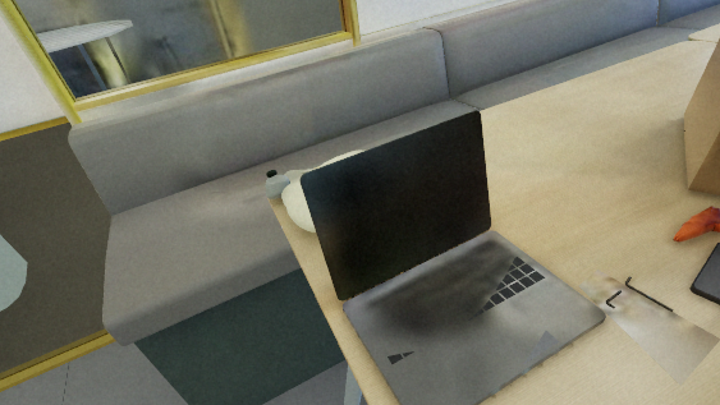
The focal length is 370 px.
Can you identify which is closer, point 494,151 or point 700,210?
point 700,210

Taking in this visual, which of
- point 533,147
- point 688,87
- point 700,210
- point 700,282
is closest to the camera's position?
point 700,282

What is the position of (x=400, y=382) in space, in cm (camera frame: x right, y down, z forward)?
(4.8, 21.5, 43.4)

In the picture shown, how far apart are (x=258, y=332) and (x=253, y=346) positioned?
68 mm

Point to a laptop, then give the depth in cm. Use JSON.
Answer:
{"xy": [430, 183], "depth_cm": 54.8}

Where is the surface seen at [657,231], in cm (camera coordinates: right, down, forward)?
(47.3, 4.8, 59.3)

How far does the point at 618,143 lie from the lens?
2.663ft

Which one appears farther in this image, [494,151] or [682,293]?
[494,151]

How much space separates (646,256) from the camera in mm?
557

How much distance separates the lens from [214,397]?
1.33 metres

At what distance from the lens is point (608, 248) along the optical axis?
57.8cm

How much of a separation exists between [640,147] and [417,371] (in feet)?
2.31

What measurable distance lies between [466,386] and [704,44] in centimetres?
145.9

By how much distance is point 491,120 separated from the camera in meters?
0.97

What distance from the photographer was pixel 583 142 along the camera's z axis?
2.732 feet

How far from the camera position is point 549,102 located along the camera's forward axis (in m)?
1.01

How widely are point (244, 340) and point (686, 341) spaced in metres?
1.17

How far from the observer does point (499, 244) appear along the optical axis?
59.5 cm
